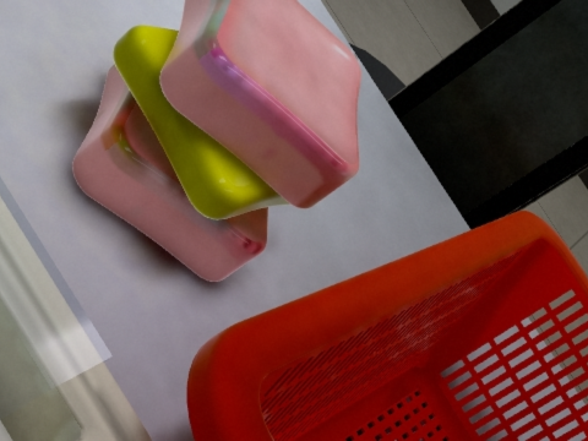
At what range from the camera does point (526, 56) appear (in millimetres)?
851

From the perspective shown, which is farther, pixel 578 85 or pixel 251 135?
pixel 578 85

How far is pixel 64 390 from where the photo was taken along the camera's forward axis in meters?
0.274

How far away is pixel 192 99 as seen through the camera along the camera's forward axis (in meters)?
0.404

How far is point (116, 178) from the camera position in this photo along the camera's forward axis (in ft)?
1.405

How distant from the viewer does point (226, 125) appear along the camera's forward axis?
413 mm

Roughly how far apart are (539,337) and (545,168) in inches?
13.84

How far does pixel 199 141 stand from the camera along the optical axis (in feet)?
1.380

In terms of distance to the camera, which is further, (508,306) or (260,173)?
(508,306)

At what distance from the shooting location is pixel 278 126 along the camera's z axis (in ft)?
1.353

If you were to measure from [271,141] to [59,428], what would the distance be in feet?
0.575

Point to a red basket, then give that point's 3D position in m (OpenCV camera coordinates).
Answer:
(404, 338), at (0.048, 0.051, 0.444)

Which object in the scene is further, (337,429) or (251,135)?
(337,429)

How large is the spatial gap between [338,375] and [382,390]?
0.136 metres

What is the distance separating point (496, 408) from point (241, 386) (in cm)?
30.6

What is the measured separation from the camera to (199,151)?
0.419m

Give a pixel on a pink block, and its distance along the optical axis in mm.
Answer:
(267, 67), 416 mm

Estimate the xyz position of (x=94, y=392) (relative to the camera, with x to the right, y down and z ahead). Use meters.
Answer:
(-0.055, 0.047, 0.282)

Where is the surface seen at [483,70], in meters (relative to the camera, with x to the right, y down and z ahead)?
(0.161, -0.128, 0.870)
